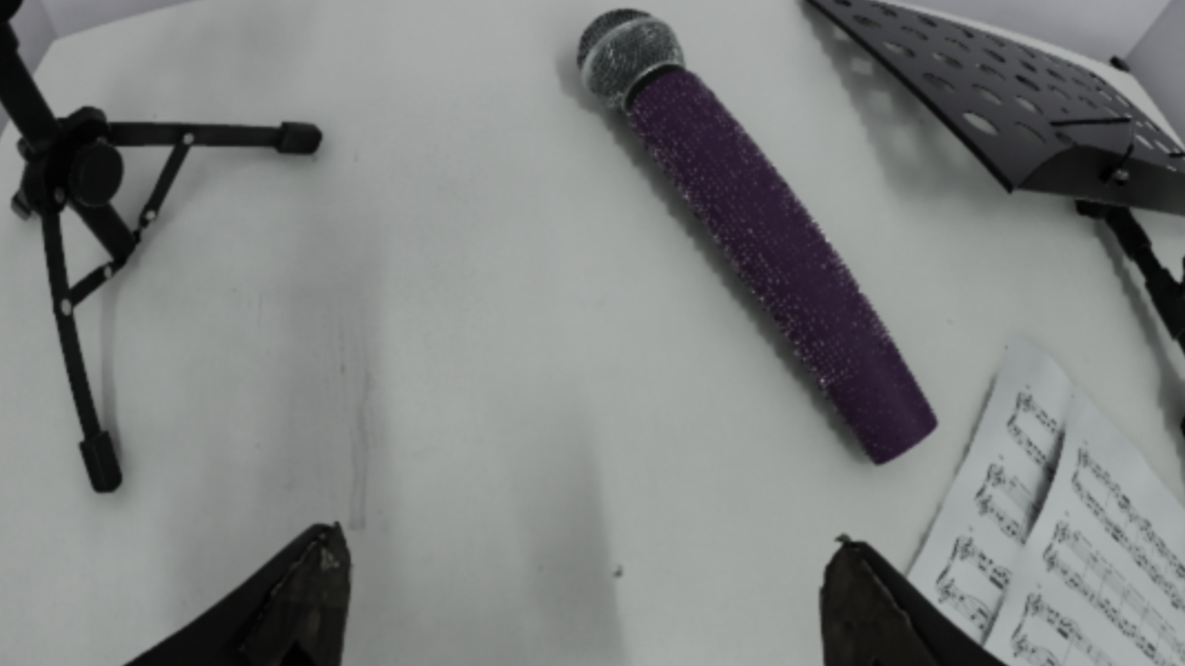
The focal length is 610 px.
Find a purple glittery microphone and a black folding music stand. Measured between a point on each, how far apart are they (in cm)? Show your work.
Purple glittery microphone: pixel (715, 167), depth ~ 23.5 cm
Black folding music stand: pixel (1108, 172), depth ~ 21.0 cm
Difference across the image ~ 19.1 cm
Depth difference = 23.5 - 21.0 = 2.5 cm
Distance = sqrt(difference across the image**2 + depth difference**2) = sqrt(19.1**2 + 2.5**2) = 19.3 cm
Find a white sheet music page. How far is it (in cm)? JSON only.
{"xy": [1010, 447], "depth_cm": 23.7}
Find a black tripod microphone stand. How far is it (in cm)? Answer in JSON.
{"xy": [76, 180], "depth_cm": 14.4}
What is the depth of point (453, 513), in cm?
19.5
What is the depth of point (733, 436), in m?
0.223
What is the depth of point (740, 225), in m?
0.231
